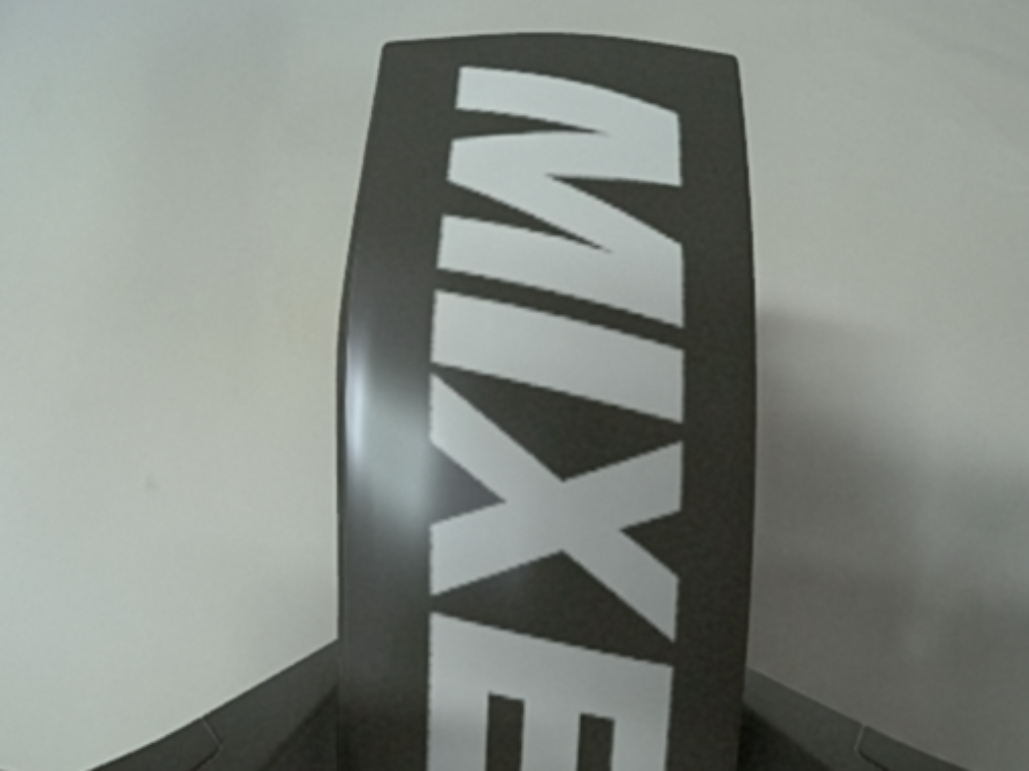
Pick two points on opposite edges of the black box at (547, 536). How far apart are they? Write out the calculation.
Actual size: about 4.1 cm
Edge pixels: (337, 536), (755, 536)
Size in the image = 755 - 337 = 418 px
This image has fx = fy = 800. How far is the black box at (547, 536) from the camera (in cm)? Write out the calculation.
Depth = focal length * actual size / size in the image = 800 * 4.1 / 418 = 7.8 cm
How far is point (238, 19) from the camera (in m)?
0.207
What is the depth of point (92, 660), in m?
0.182
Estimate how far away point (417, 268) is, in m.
0.075
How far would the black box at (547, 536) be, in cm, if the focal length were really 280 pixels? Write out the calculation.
Depth = focal length * actual size / size in the image = 280 * 4.1 / 418 = 2.7 cm
